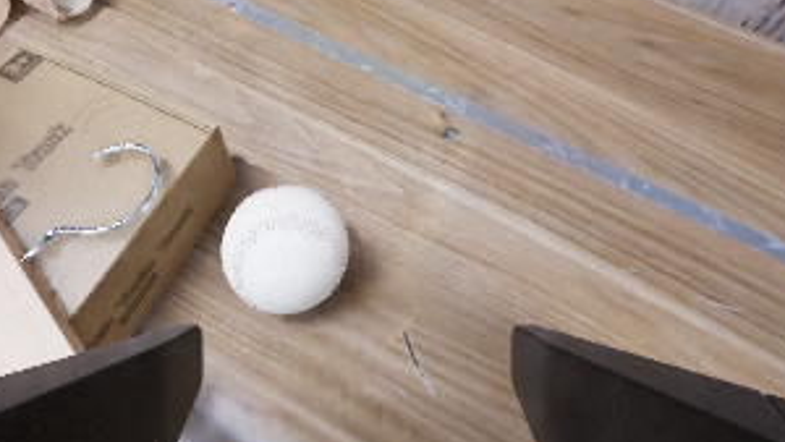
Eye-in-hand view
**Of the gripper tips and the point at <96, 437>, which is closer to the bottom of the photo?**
The point at <96, 437> is nearer the bottom of the photo than the gripper tips.

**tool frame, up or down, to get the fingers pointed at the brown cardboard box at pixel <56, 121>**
It's up.

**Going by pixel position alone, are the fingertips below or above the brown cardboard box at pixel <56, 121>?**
The fingertips appear below the brown cardboard box at pixel <56, 121> in the photo.

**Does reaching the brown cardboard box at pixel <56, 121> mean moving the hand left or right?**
Confirmed: left.

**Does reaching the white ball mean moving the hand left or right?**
Confirmed: left.

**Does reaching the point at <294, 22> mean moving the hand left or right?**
Confirmed: left.

